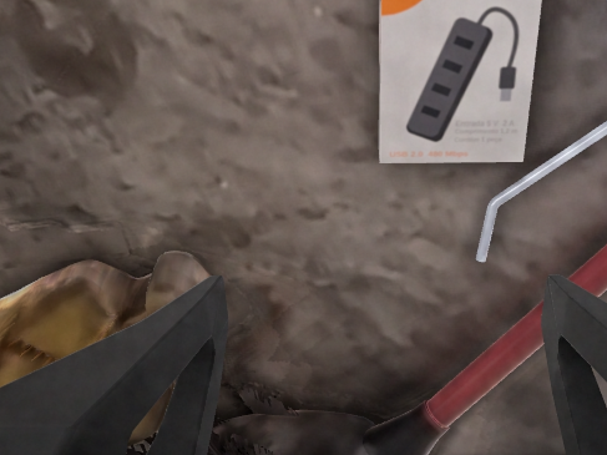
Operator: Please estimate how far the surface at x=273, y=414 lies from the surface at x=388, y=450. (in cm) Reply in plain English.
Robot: The 3D distance between the surface at x=273, y=414 and the surface at x=388, y=450 comes to 6.2 cm.
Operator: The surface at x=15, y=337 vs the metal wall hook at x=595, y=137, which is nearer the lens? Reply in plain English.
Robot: Comparing how far the surface at x=15, y=337 and the metal wall hook at x=595, y=137 are from the camera, the nearer is the metal wall hook at x=595, y=137.
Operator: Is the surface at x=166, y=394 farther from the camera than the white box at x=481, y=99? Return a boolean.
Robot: true
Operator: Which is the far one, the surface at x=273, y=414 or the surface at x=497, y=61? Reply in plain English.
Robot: Of the surface at x=273, y=414 and the surface at x=497, y=61, the one with the larger depth is the surface at x=273, y=414.
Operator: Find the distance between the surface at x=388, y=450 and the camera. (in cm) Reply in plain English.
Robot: In camera coordinates, the surface at x=388, y=450 has a depth of 35.6 cm.
